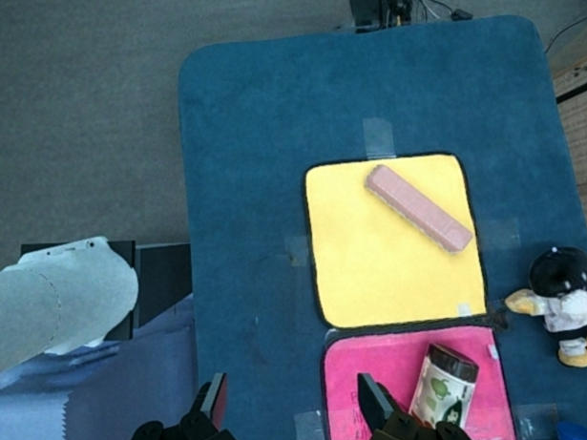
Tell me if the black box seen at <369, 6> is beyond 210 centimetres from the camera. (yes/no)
No
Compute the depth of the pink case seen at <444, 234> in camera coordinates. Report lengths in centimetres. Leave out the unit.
43.8
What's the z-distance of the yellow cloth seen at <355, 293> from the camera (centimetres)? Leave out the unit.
45.2
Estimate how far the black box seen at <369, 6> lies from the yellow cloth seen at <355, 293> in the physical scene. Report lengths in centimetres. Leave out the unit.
145.5
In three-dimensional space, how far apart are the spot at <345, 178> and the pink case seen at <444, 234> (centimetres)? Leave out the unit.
18.6
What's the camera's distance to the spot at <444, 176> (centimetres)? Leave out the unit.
47.1
